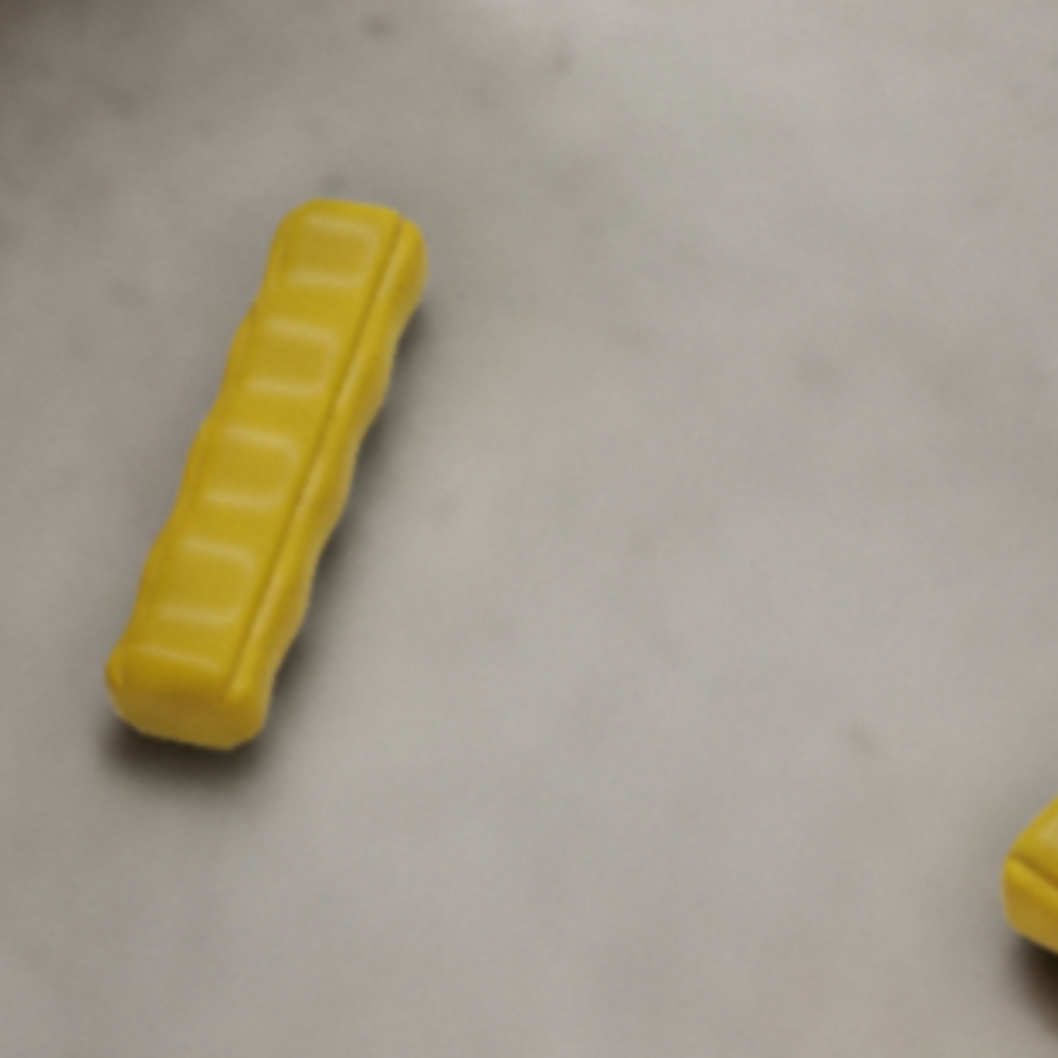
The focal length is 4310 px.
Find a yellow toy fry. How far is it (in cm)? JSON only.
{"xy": [181, 632], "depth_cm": 34.5}
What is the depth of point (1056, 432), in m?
0.355
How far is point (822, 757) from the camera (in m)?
0.340
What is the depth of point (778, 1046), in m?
0.325
